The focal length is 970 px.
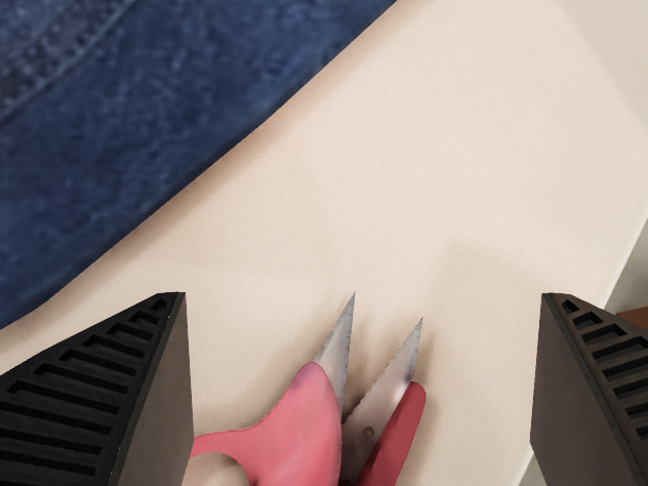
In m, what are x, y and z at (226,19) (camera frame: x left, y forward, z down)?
(0.022, 0.213, -0.049)

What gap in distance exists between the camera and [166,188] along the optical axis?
208 millimetres

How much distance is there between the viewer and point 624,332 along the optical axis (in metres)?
0.139

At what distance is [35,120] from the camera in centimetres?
20.7

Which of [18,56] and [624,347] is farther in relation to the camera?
[18,56]

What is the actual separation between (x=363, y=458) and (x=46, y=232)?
82 millimetres

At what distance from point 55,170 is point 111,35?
0.105 feet

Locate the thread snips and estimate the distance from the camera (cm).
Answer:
(307, 462), 20.0 cm

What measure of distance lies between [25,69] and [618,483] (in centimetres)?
15.3

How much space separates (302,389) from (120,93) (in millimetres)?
75

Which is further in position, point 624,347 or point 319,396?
point 319,396

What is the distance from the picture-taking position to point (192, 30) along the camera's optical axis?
0.696 ft

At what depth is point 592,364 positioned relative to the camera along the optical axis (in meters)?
0.130

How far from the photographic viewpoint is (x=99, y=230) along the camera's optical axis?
205 mm

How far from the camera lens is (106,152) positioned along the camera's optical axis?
8.15 inches

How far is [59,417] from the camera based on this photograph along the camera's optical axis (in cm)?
11.9

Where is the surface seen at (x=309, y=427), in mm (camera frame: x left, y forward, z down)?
(3, 201, 38)

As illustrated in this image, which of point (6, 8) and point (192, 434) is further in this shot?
point (6, 8)
